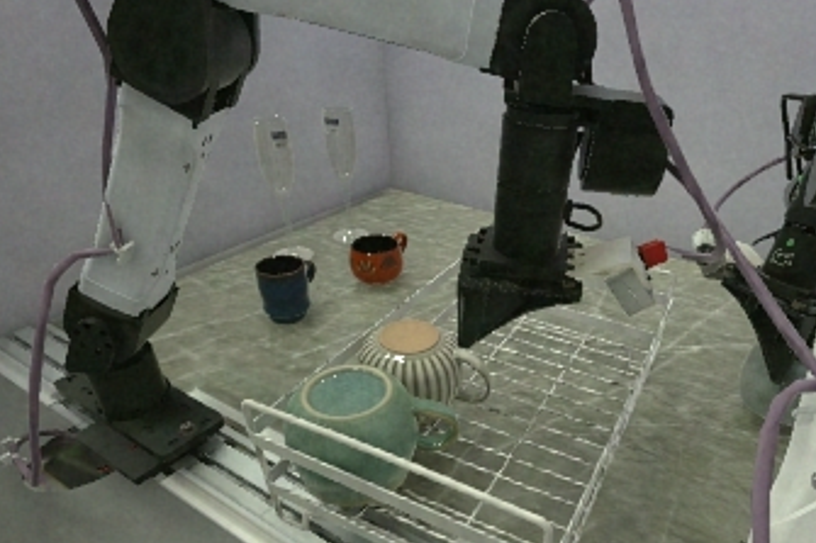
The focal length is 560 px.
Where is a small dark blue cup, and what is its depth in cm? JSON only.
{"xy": [286, 308], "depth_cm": 75.2}
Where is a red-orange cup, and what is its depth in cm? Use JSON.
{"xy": [376, 249], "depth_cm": 90.8}
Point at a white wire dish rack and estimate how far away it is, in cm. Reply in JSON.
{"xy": [313, 463], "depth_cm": 41.6}
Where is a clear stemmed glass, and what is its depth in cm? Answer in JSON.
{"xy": [278, 178], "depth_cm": 85.6}
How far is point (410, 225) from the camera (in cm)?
108.3
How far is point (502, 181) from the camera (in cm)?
42.4
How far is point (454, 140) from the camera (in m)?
1.123
